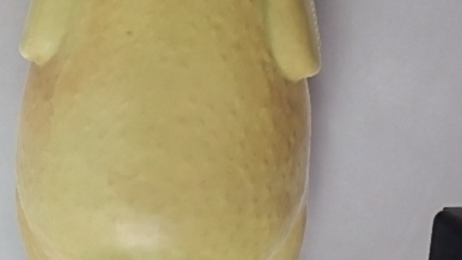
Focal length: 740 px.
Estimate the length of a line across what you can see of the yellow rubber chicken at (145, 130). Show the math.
Real span ~ 7.8 cm
Edge pixels: (18, 126), (309, 137)
Span in pixels = sqrt((309 - 18)**2 + (137 - 126)**2) = 291 px
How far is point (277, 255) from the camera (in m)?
0.222
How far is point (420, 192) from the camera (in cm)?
25.1
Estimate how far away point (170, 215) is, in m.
0.177
